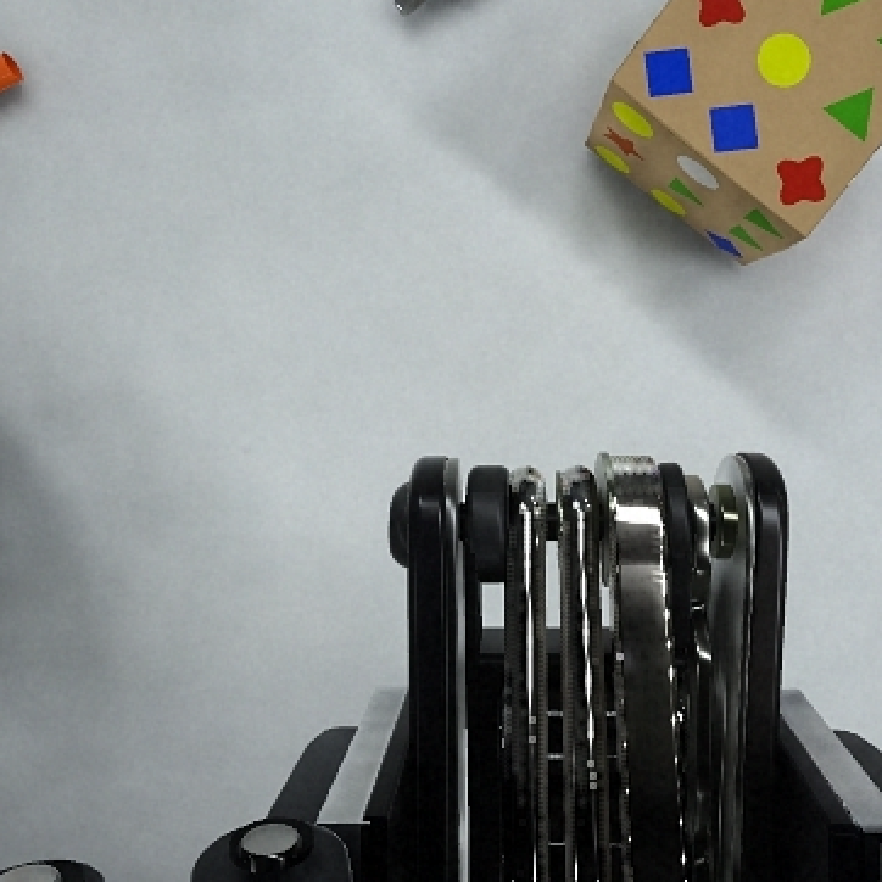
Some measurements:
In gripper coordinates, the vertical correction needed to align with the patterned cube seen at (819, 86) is 11.0 centimetres up.
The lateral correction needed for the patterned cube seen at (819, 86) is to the right.
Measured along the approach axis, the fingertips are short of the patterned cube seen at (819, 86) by 7.2 centimetres.
